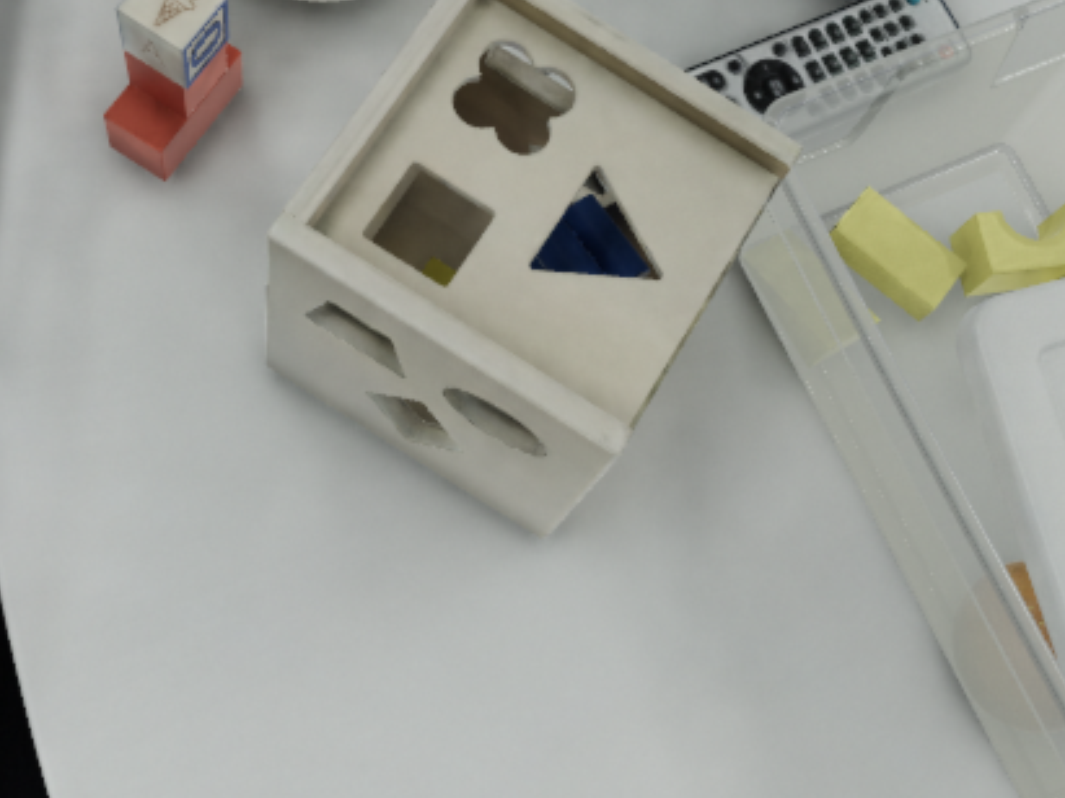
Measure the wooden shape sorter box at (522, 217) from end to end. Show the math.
Real span ≈ 19.0 cm
Edge pixels: (383, 439), (634, 40)
Apparent span = √((634 - 383)² + (439 - 40)²) = 471 px
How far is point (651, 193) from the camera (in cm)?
54.7
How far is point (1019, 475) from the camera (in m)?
0.545
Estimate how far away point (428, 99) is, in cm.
54.1
